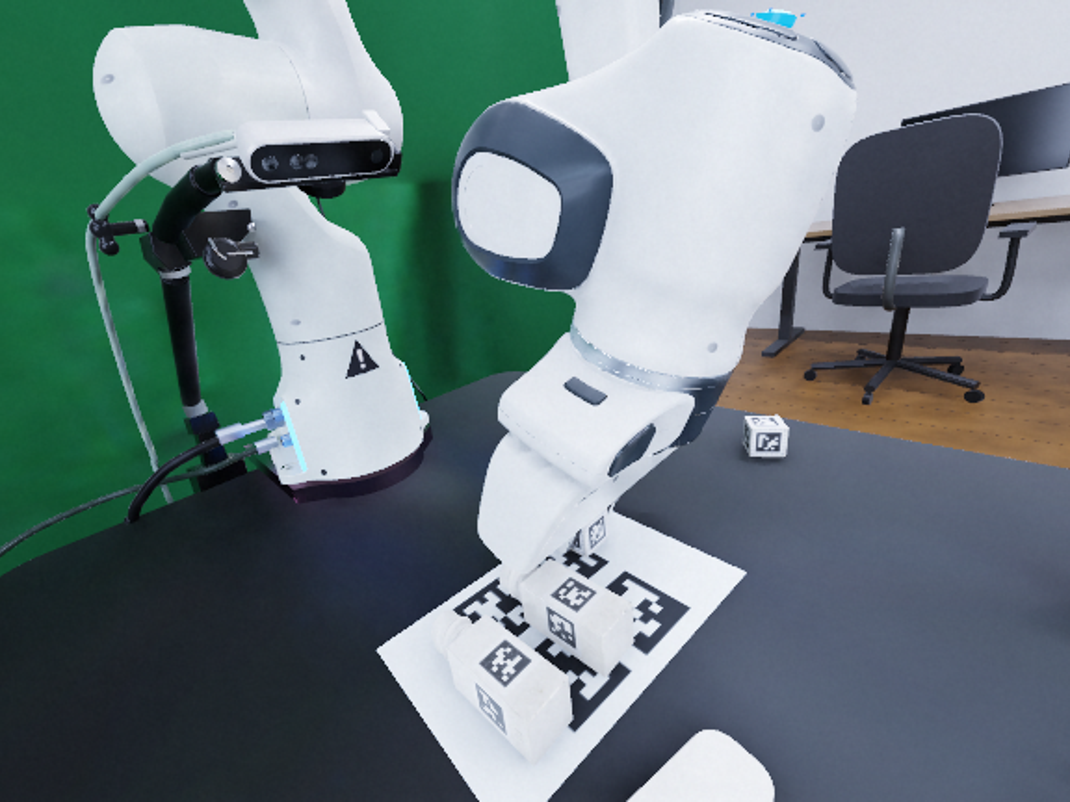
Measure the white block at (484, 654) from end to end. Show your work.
Actual span ≈ 8.7 cm
Endpoints: (442, 612), (562, 733)
Span in the image = √((562 - 442)² + (733 - 612)²) = 170 px
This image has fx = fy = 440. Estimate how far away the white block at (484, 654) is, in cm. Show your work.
Distance = focal length · actual span / span in the image = 440 · 8.7 / 170 = 22.5 cm
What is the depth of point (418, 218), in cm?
108.1
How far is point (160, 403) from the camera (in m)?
0.787
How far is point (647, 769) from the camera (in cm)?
19.8
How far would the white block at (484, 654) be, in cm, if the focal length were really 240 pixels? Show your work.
Distance = focal length · actual span / span in the image = 240 · 8.7 / 170 = 12.3 cm
